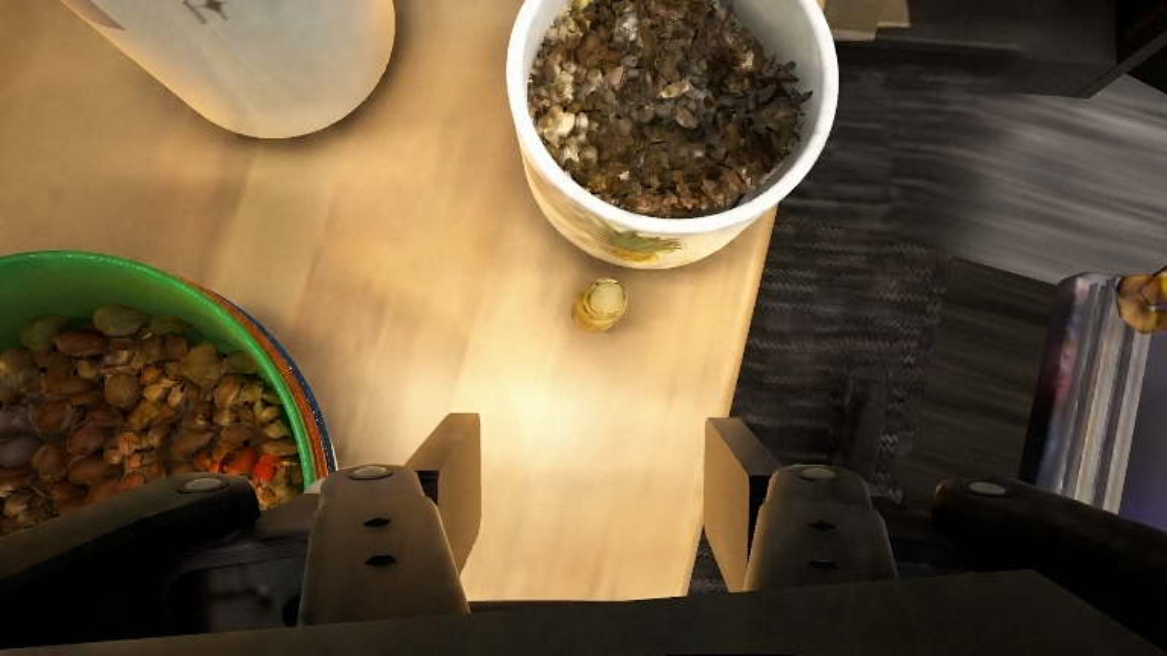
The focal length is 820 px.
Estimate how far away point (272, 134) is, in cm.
24.0
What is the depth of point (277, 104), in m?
0.22
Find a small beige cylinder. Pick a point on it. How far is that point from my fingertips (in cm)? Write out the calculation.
Where the fingertips would meet: at (591, 471), depth ≈ 15.0 cm
Small beige cylinder: at (590, 301), depth ≈ 22.0 cm
Ahead = object depth - fingertip depth = 22.0 - 15.0 = 7.0 cm
Right of the fingertips ≈ 0.0 cm
Down from the fingertips ≈ -3.3 cm
Straight-line distance = sqrt(ahead^2 + right^2 + down^2) = sqrt(7.0^2 + 0.0^2 + (-3.3)^2) = 7.7 cm
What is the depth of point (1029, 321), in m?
1.26
